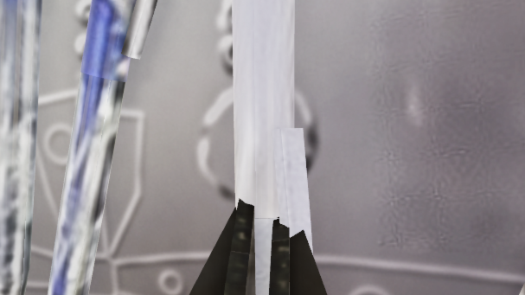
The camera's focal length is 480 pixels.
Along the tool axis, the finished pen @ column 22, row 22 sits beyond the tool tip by 4.8cm.
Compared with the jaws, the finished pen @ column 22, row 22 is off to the left.
